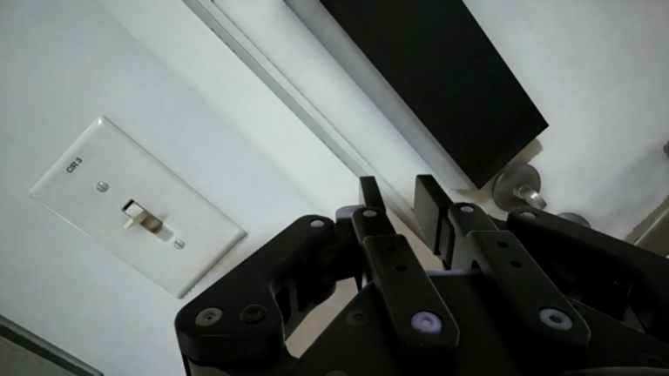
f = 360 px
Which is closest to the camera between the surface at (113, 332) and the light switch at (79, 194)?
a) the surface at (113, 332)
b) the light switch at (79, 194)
b) the light switch at (79, 194)
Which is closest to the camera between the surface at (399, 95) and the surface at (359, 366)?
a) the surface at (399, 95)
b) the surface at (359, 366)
b) the surface at (359, 366)
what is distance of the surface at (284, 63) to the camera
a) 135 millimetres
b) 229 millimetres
b) 229 millimetres
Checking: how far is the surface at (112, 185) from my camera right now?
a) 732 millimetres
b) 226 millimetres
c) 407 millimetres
b) 226 millimetres
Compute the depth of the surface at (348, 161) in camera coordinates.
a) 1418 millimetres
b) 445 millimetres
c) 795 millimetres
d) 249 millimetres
d) 249 millimetres
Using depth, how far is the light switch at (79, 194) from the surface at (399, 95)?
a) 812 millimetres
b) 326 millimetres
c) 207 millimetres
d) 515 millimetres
c) 207 millimetres
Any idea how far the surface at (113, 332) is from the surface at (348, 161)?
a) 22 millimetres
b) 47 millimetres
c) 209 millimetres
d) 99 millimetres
c) 209 millimetres
